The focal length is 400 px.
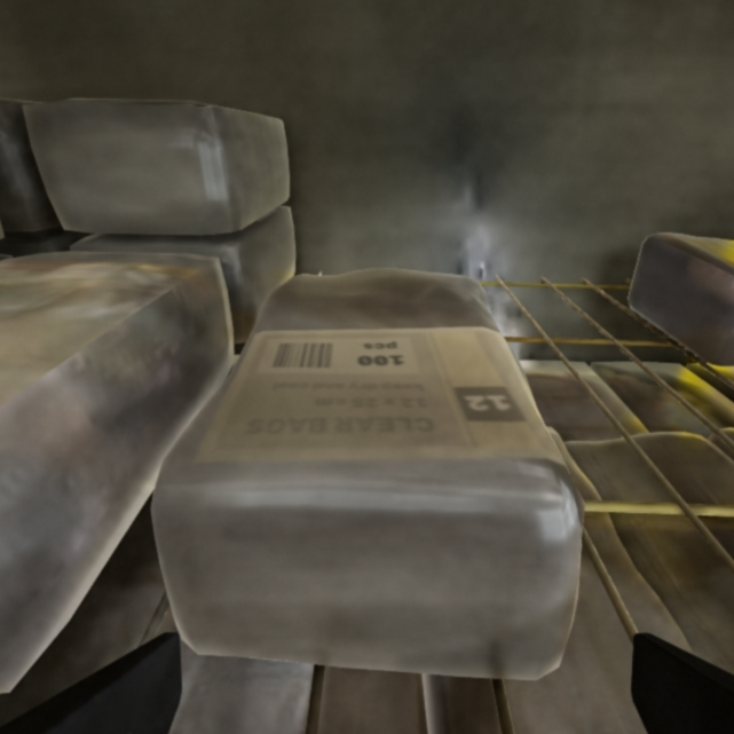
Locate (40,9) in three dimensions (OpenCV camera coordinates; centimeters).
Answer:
(-29.3, -32.2, 35.7)

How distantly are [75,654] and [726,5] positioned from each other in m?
0.63

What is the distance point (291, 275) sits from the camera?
40.8cm

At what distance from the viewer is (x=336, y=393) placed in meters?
0.12

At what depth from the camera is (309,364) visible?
0.428ft

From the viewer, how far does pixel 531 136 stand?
1.237ft

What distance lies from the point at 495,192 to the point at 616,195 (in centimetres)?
12.5

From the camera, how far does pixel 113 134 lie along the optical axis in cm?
22.0

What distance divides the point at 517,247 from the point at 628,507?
0.33 metres

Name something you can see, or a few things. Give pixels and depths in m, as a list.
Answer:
- plastic-wrapped pack [361, 389]: 0.118 m

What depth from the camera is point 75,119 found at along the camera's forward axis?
21.8cm

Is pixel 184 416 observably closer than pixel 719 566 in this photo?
Yes

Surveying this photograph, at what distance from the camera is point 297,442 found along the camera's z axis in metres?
0.10

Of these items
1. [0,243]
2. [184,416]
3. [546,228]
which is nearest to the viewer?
[184,416]

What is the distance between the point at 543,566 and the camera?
0.300 feet

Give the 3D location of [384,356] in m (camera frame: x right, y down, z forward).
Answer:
(0.006, -0.004, 0.135)

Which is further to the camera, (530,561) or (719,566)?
(719,566)

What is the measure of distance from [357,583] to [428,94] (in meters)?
0.41
